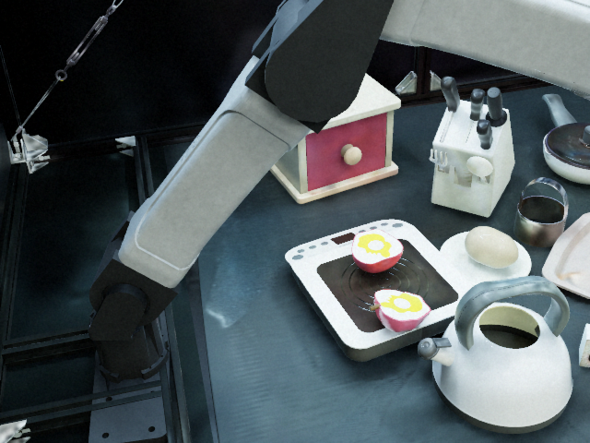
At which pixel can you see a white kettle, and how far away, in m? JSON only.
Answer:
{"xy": [491, 372], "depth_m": 0.617}

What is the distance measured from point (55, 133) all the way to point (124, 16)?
20.2 centimetres

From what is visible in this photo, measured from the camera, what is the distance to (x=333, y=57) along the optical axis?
459mm

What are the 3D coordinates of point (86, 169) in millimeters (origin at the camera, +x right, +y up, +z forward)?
(-293, 73, 1015)

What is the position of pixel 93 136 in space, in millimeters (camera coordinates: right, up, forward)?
(-293, 124, 1052)

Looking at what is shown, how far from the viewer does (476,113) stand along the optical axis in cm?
81.1

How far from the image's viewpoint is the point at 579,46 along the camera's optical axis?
1.537ft

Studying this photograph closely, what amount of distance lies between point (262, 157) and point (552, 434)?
35.6cm

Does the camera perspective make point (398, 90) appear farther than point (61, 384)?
Yes

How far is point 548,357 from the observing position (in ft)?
2.037

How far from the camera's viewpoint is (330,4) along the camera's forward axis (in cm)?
43.8

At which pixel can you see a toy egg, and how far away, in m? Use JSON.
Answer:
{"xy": [486, 245], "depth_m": 0.783}

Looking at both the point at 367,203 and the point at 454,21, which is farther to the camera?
the point at 367,203

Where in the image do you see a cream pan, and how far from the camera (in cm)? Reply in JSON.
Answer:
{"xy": [566, 171], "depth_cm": 91.8}

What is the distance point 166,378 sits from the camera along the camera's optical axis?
677mm

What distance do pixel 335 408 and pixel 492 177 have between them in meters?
0.343

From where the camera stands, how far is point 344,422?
652mm

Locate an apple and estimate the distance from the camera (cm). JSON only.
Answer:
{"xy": [382, 256], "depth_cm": 73.9}

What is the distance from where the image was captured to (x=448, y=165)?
0.862m

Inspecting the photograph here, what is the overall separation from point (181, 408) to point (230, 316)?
0.458ft

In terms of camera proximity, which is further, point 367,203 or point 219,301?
point 367,203
